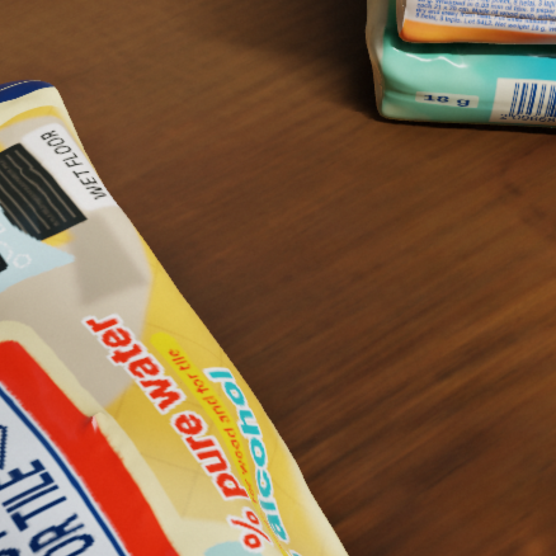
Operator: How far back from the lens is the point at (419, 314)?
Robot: approx. 18.1 in
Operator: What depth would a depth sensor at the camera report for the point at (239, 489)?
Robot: approx. 15.2 in
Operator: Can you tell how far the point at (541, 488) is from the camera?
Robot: approx. 17.1 in
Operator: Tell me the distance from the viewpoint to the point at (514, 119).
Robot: approx. 19.2 in
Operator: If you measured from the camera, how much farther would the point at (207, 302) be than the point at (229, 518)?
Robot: approx. 3.1 in
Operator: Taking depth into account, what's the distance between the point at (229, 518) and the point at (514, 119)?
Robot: approx. 5.7 in
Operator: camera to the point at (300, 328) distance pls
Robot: approx. 17.9 in
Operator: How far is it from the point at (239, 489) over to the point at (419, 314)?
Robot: approx. 3.4 in
